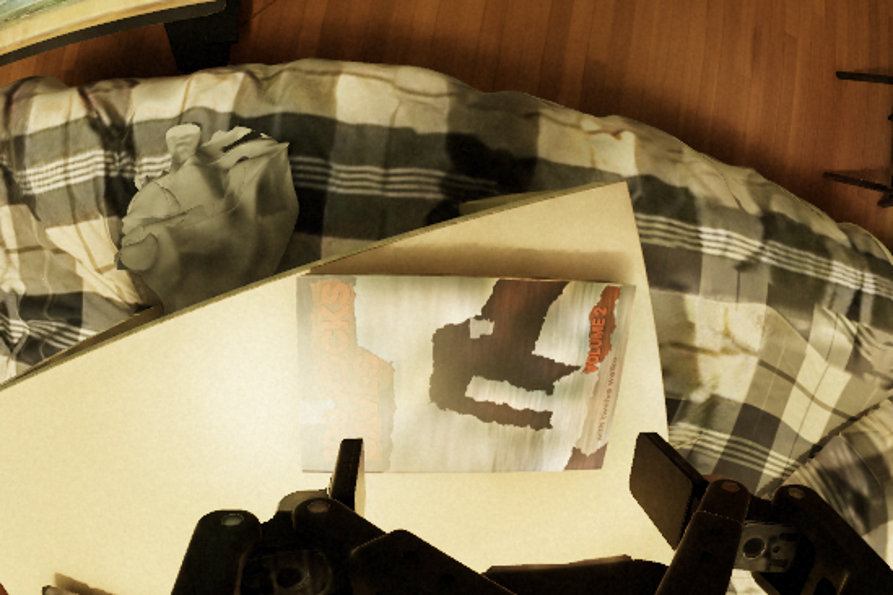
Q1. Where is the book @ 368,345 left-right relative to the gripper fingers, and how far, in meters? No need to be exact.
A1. It's 0.05 m left.

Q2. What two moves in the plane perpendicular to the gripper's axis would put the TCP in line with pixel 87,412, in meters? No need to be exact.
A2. Move 0.23 m left and 0.04 m down.

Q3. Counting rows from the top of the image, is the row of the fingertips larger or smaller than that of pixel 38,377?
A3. The row number is larger for the fingertips.

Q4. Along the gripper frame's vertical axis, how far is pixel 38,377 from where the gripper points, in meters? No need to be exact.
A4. It's 0.02 m down in the gripper's frame.

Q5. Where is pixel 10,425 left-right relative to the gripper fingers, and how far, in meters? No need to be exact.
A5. It's 0.31 m left.

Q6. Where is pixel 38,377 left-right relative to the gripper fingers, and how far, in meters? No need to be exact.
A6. It's 0.27 m left.

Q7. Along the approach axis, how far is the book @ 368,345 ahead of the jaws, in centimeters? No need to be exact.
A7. Close to 10 cm.

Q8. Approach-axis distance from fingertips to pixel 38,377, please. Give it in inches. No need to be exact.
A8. Roughly 5 in ahead of the tips.

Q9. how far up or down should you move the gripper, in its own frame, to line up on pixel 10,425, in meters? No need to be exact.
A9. The gripper should go 0.05 m down.

